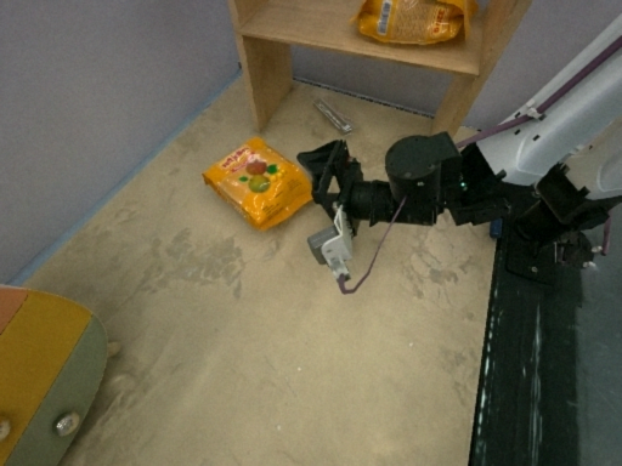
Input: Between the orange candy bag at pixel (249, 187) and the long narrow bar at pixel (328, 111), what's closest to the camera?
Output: the orange candy bag
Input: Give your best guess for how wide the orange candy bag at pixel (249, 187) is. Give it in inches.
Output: roughly 5.1 in
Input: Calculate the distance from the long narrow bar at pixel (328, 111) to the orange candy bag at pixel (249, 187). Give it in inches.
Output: roughly 12.3 in
